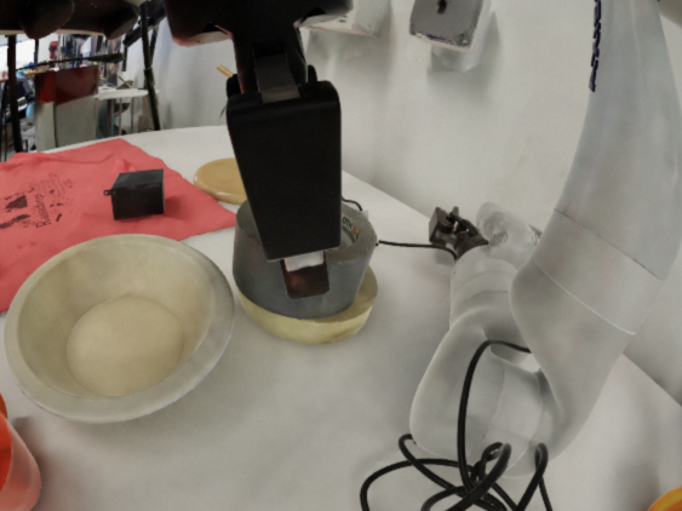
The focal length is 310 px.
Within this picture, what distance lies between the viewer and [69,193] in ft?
0.94

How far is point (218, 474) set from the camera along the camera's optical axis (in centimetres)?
12.5

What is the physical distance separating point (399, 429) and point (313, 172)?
6.77 inches

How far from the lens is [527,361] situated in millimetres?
259

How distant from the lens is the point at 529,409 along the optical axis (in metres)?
0.13

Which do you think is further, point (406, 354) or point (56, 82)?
point (56, 82)

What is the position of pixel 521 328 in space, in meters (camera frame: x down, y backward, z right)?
(0.034, -0.129, 0.087)

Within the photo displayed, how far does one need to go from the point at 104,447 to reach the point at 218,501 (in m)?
0.07

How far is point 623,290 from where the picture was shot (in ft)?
0.28

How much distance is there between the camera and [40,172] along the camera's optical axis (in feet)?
1.01

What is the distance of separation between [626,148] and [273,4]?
137 mm

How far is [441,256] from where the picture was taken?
392 millimetres

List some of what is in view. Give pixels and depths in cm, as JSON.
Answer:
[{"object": "black power adapter", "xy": [129, 194], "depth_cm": 25.7}, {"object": "cream bowl", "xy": [62, 344], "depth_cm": 14.4}, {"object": "beige tape roll", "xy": [349, 325], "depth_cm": 22.1}, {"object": "black cable", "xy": [543, 464], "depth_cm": 8.4}]

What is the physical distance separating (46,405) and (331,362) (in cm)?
18.2

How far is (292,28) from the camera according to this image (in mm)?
77

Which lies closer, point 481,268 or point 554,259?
point 554,259

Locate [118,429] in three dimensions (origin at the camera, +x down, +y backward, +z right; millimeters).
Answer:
(97, -123, -125)

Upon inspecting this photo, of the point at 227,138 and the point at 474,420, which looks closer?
the point at 474,420
